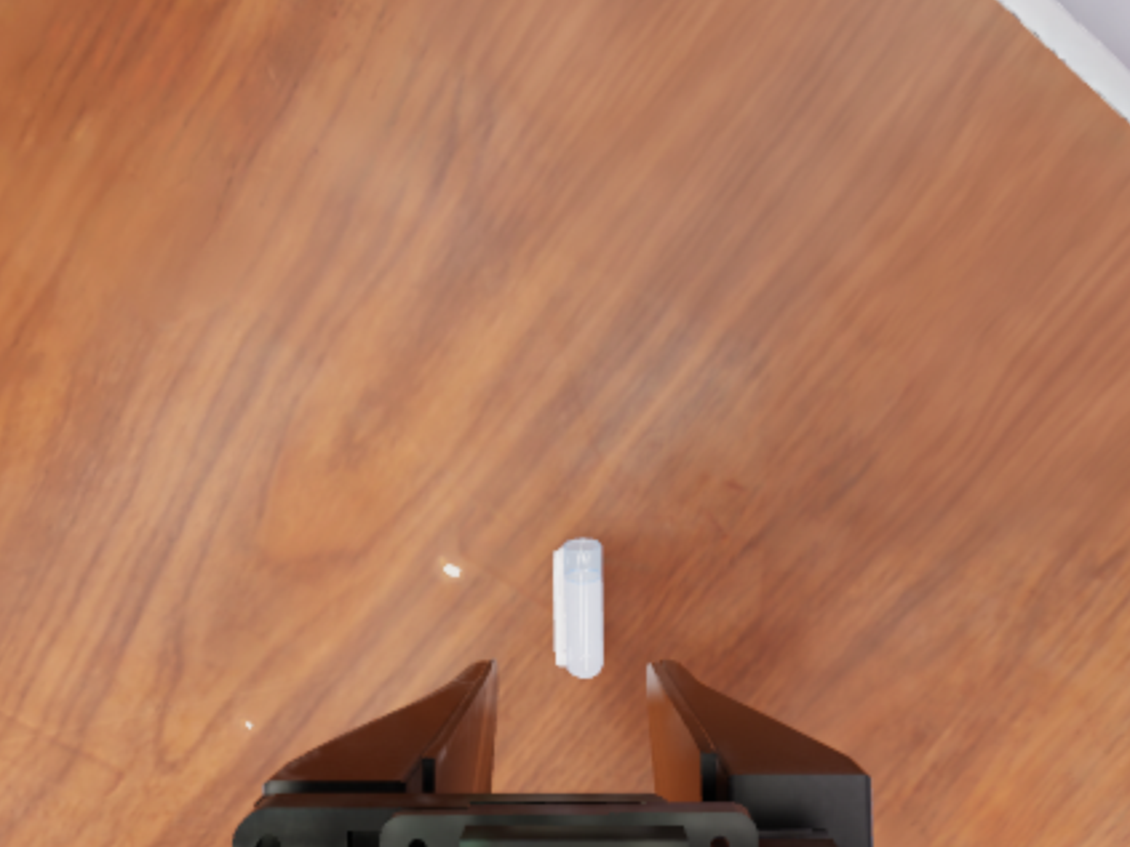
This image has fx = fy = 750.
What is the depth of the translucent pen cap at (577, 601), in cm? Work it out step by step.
Actual span ≈ 4.2 cm
Edges: (575, 540), (581, 678)
Span in pixels = √((581 - 575)² + (678 - 540)²) = 138 px
Distance from the camera = focal length × actual span / span in pixels = 750 × 4.2 / 138 = 22.8 cm
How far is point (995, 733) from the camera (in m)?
0.248
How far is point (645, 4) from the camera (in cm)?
20.2
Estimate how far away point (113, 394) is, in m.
0.224
